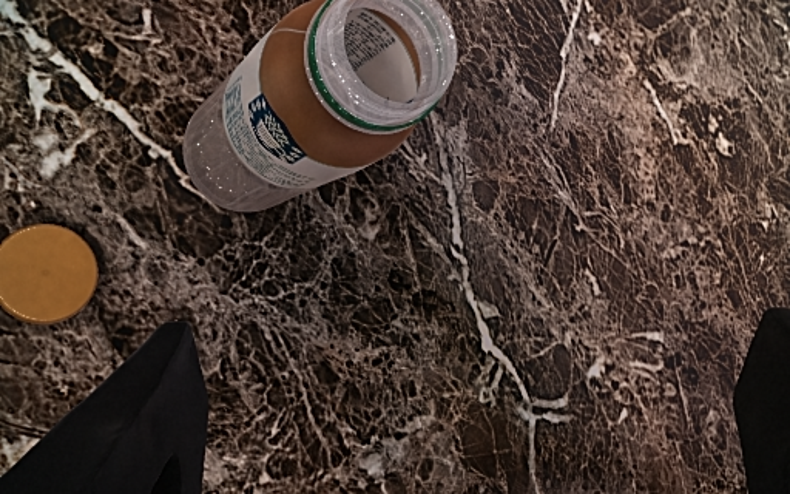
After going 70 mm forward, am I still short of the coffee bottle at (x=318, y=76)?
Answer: Yes.
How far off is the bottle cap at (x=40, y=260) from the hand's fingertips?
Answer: 266 mm.
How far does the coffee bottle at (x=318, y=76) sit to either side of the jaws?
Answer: 29 mm left.
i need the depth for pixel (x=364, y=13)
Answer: 261 mm.
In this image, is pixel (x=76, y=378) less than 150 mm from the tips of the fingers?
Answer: No.
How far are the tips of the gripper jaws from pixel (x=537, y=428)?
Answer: 343 mm.
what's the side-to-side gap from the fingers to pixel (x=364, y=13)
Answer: 19 mm left.
